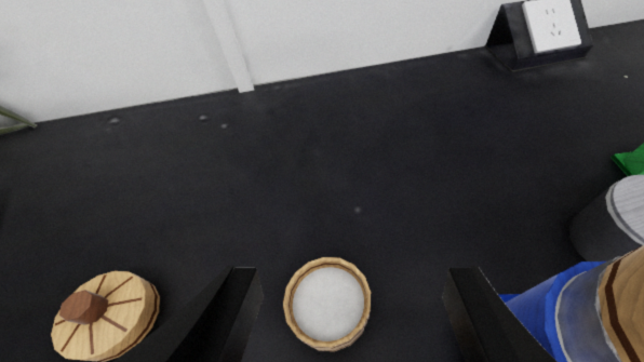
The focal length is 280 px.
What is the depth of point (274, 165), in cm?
36.3
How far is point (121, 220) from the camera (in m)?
0.319
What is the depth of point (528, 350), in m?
0.088
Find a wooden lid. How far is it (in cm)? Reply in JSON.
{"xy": [97, 331], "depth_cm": 22.5}
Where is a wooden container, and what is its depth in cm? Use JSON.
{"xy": [329, 292], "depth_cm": 24.5}
